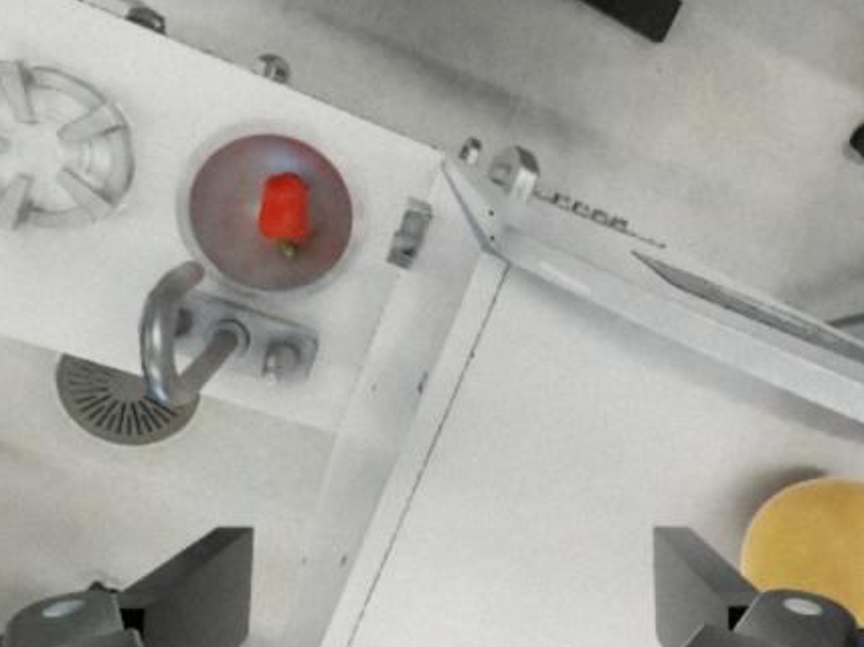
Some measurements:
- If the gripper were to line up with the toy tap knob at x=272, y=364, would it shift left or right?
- Left.
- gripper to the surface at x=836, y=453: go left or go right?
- Right.
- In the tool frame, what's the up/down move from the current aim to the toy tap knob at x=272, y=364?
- Up 26 mm.
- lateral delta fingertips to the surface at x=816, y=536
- Right 102 mm.
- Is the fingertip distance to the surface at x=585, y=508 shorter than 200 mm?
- Yes.
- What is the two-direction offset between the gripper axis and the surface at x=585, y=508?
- Right 39 mm, then down 10 mm.
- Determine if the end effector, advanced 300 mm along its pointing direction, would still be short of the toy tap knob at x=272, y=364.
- Yes.
